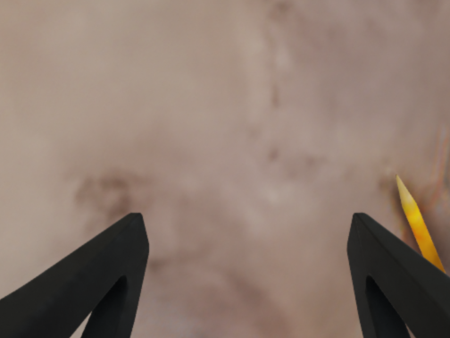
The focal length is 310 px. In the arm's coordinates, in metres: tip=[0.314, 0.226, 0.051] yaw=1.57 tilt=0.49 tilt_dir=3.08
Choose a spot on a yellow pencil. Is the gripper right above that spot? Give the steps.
Yellow pencil: at (412, 216)
Where the gripper would land: (246, 178)
Error right in the picture ≈ 0.089 m
Error up in the picture ≈ -0.019 m
Picture right, in the arm's axes = (cos(yaw), sin(yaw)) = (cos(1.57), sin(1.57)) = (0.001, 1.000)
Picture up, in the arm's axes = (-sin(yaw), cos(yaw)) = (-1.000, 0.001)
Move = error right × picture right + error up × picture up = 0.089 × (0.001, 1.000) + (-0.019) × (-1.000, 0.001) = (0.019, 0.089) m
Target = tip + move = (0.314, 0.226) + (0.019, 0.089) = (0.333, 0.315) m
Length of the move = √(0.019² + 0.089²) = 0.091 m
Lined up (within 0.02 m)? 0.091 ≥ 0.02, so no
